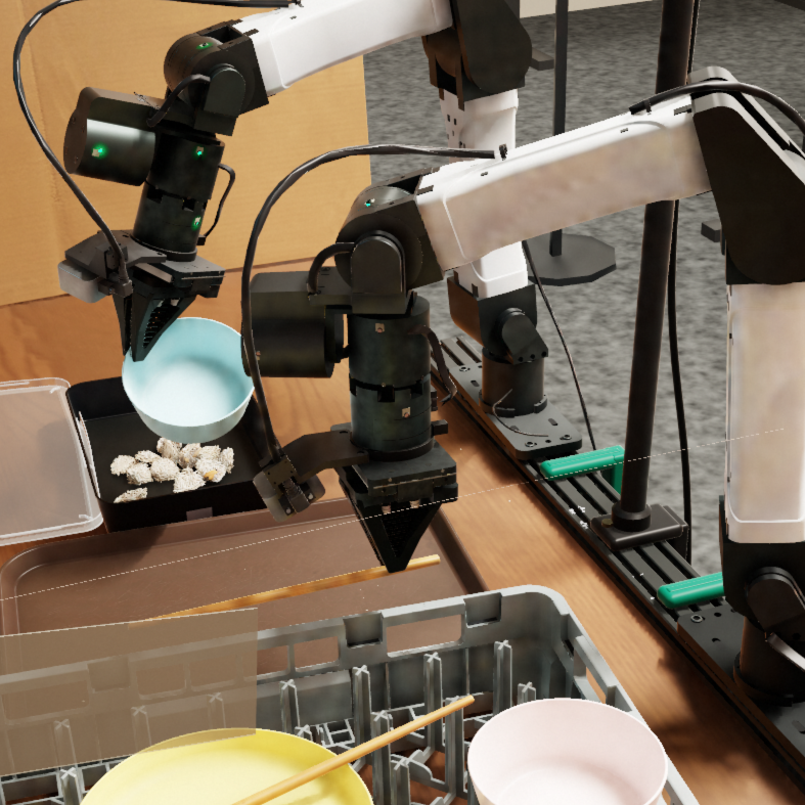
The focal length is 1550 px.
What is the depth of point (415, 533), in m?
1.13
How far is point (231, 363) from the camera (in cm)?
141.1
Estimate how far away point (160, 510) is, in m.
1.43
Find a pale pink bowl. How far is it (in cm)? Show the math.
Location: (520, 761)
Edges: (472, 784), (664, 784)
Span in pixels = 664 - 472 = 192 px
True span ≈ 11.5 cm
Depth = focal length × true span / span in pixels = 1550 × 11.5 / 192 = 92.8 cm
